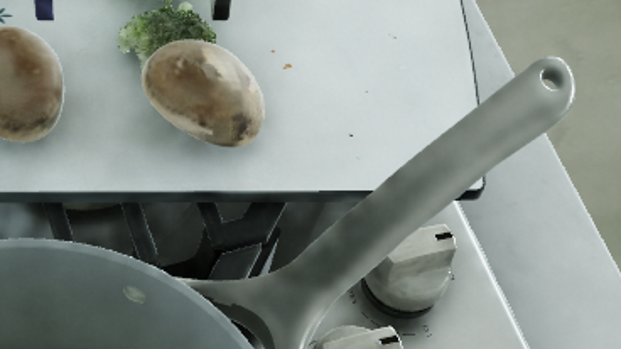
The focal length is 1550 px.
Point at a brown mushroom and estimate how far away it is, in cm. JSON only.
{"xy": [12, 88], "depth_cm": 71.1}
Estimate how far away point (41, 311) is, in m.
0.636
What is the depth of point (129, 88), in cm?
77.3
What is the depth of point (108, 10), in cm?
80.0
